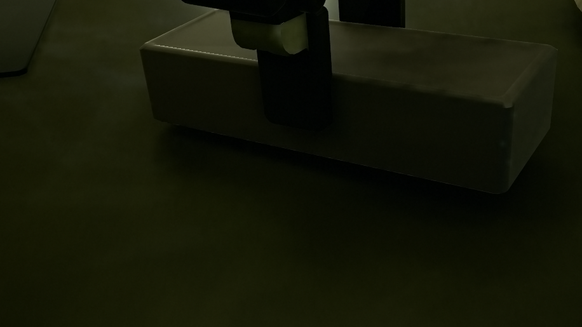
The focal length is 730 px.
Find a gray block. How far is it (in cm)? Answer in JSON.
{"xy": [490, 93], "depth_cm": 19.3}
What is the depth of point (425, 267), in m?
0.190
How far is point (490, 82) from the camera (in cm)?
19.9
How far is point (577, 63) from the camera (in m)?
0.289
